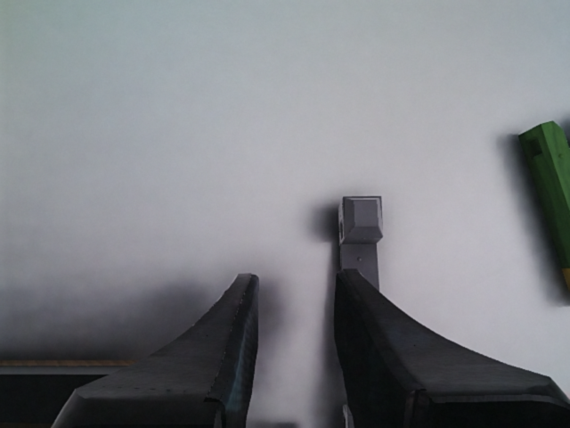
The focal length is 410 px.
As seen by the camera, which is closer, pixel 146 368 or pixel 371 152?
pixel 146 368

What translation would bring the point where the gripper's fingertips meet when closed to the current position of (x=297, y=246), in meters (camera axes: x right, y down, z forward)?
(0.001, -0.013, 0.034)

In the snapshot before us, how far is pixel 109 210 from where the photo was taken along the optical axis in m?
0.161

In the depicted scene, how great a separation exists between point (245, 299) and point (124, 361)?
3.19 inches

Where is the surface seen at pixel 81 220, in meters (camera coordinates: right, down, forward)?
(-0.081, 0.003, 0.161)

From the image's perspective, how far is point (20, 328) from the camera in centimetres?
15.8

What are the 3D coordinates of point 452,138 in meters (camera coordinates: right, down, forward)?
(0.066, -0.030, 0.160)

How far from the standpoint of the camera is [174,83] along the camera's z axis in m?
0.165

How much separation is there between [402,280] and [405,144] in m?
0.053

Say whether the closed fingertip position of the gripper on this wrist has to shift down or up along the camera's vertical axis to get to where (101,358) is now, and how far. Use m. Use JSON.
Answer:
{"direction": "down", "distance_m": 0.030}

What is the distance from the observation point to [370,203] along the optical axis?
0.137 metres

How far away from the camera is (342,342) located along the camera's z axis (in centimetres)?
11.1

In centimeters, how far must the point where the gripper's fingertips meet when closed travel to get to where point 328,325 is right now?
3.8

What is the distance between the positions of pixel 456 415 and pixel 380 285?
105 millimetres

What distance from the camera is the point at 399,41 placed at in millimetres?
164

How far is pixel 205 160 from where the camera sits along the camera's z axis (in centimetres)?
16.2

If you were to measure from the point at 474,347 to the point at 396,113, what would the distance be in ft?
0.309

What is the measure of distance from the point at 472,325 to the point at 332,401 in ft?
0.197

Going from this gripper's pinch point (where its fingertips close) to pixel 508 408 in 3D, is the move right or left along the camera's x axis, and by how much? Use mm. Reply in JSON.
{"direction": "right", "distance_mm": 25}

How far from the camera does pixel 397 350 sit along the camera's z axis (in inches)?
2.83

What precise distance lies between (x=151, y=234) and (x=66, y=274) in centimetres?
3.7

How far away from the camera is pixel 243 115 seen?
163mm

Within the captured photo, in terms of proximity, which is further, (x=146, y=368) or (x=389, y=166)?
(x=389, y=166)

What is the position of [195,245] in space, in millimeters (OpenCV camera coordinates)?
(-35, 12, 159)
